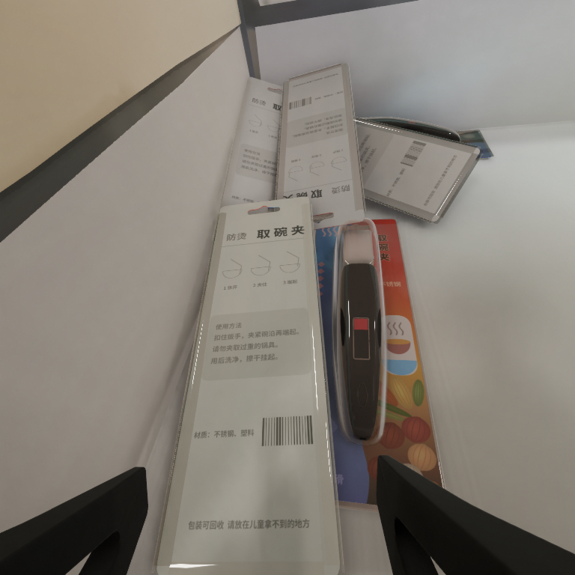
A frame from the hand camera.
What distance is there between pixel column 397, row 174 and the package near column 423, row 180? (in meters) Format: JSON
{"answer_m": 0.024}
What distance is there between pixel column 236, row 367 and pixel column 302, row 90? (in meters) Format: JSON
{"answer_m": 0.306}
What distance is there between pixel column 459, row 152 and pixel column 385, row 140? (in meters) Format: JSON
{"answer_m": 0.067}
